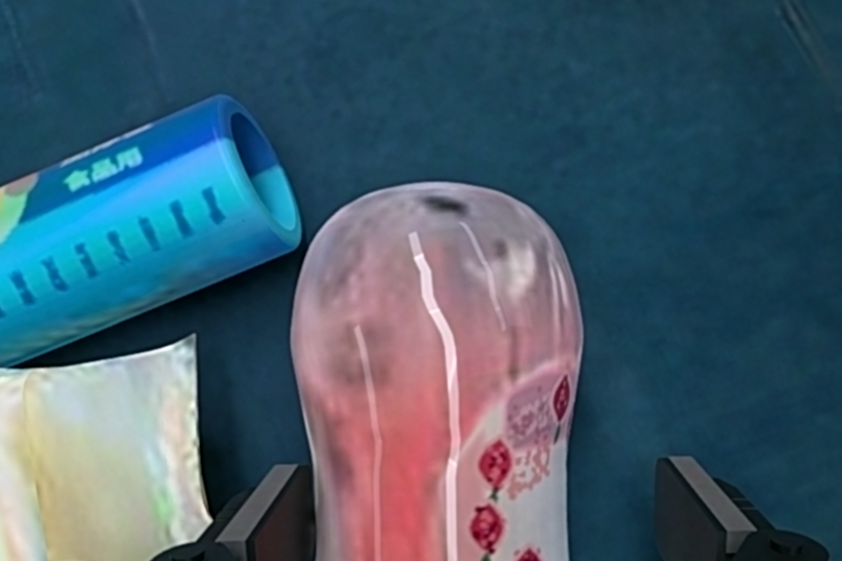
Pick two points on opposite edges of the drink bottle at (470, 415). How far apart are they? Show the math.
Real size ≈ 5.8 cm
Edge pixels: (306, 429), (572, 408)
Size in the image = √((572 − 306)² + (429 − 408)²) = 267 px
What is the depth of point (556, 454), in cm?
14.3
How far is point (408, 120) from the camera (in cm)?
20.3
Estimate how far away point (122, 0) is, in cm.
22.1
